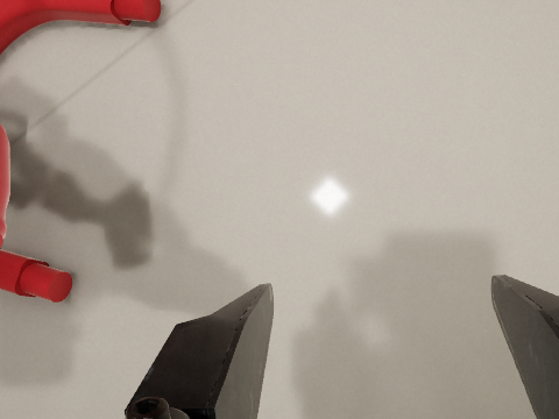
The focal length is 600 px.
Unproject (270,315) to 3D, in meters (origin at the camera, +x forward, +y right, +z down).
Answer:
(0.135, -0.002, 0.024)

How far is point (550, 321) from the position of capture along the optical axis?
3.76 inches

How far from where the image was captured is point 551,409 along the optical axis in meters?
0.095

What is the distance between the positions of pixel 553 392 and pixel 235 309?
5.7cm

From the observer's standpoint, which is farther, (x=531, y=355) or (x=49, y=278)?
(x=49, y=278)

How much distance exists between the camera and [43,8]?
351 millimetres

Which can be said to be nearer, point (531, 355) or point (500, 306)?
point (531, 355)

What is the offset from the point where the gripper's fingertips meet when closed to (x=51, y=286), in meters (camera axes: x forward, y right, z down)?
(0.165, -0.136, 0.020)

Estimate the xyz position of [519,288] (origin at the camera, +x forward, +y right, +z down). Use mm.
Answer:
(117, 48, 16)

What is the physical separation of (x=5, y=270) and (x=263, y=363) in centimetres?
23.3

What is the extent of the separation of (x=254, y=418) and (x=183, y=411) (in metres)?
0.031

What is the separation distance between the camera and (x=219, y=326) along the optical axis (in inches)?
4.10

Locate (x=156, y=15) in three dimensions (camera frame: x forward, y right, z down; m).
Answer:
(0.334, -0.068, -0.107)

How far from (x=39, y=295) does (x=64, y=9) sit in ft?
0.526

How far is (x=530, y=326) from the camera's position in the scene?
105mm

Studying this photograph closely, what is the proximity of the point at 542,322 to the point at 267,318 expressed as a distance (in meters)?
0.056

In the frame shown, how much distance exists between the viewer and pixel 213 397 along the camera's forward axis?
0.083 metres

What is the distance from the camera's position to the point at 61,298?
310 millimetres

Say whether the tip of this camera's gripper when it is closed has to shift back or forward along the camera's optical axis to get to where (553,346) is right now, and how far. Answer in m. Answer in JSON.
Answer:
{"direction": "back", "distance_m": 0.046}

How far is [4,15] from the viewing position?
1.174 ft

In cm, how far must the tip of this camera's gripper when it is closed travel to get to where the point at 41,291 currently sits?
21.9

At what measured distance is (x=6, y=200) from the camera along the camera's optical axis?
0.631 feet

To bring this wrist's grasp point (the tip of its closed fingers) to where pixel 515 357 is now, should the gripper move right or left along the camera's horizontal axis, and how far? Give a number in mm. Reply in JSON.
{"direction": "right", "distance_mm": 23}

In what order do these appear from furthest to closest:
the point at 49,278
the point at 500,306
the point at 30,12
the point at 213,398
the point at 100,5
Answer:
the point at 30,12, the point at 100,5, the point at 49,278, the point at 500,306, the point at 213,398

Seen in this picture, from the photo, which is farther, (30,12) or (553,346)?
(30,12)

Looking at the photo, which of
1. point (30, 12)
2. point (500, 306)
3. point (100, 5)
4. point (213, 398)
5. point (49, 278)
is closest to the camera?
point (213, 398)

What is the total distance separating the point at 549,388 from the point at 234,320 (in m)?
0.054
